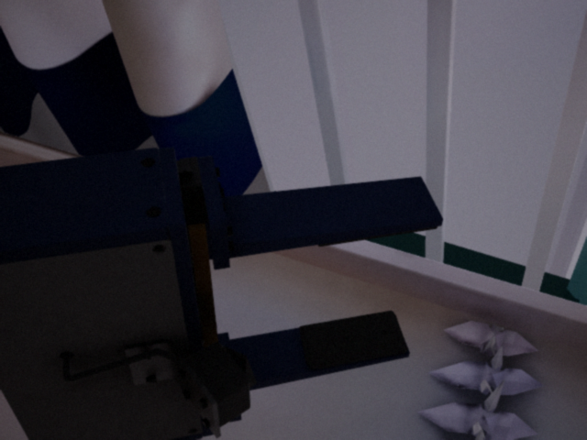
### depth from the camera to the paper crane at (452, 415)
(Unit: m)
0.496 meters

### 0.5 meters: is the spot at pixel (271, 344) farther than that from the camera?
no

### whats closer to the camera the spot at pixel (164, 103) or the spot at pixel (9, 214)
the spot at pixel (9, 214)

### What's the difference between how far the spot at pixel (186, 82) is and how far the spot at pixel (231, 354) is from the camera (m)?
0.398 meters

